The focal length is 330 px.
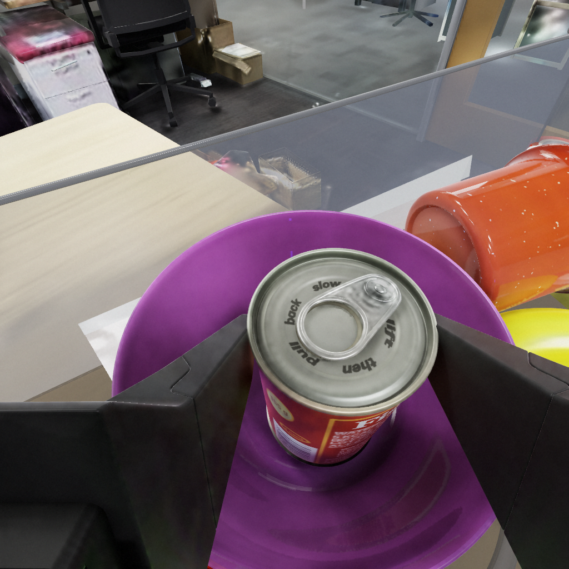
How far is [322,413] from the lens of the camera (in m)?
0.084

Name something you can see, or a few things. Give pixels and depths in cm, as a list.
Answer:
- canned food [305, 312]: 9.8 cm

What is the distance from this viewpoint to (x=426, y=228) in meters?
0.201

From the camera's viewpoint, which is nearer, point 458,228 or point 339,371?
point 339,371

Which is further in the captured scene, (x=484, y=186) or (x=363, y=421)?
(x=484, y=186)

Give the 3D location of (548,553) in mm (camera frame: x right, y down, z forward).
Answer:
(48, 49, 60)

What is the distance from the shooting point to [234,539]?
0.107 m

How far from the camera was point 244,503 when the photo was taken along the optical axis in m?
0.131

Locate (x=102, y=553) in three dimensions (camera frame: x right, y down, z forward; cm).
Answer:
(-2.3, 3.4, 4.1)

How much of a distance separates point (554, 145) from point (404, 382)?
0.185 m

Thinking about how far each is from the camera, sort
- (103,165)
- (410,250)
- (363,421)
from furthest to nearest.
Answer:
(103,165) → (410,250) → (363,421)

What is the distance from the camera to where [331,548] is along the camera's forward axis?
0.368 feet

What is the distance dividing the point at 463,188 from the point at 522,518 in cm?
15.4

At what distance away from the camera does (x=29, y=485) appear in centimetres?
4.0

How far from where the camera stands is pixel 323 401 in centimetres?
8.4

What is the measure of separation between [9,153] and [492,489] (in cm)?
51.0

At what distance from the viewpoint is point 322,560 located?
0.344ft

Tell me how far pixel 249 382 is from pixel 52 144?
1.433 feet
